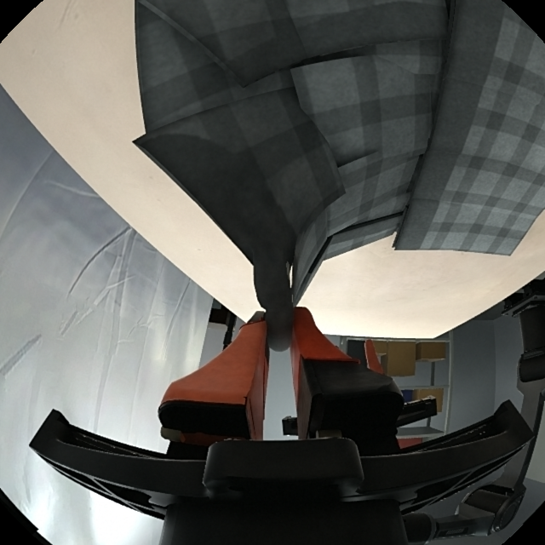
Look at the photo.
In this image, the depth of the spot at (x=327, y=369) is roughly 6.6 centimetres.
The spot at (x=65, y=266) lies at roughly 30.4 centimetres from the camera.
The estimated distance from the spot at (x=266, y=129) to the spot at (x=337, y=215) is 8.6 centimetres.
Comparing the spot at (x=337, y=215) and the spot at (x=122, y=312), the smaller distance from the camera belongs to the spot at (x=337, y=215).
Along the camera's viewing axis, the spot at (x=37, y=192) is 23.6 centimetres out.
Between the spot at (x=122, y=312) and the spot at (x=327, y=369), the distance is 50.4 centimetres.
